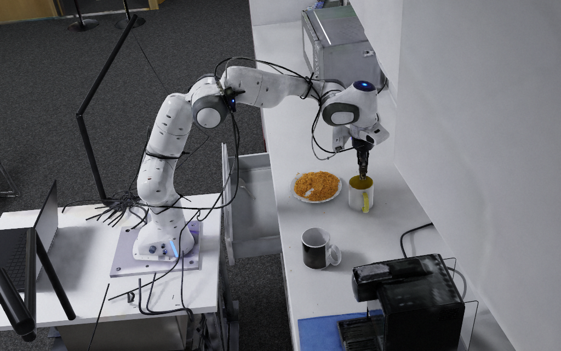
How far back from the lens is the spot at pixel (185,112)? 1.69 m.
In this picture, how far from the camera is the plate seen at (311,192)? 2.02 m.
The spot at pixel (337,18) is less than 2 m from camera, true? True or false? False.
How far is the spot at pixel (270,239) from me, looking through this camera? 2.05 m.
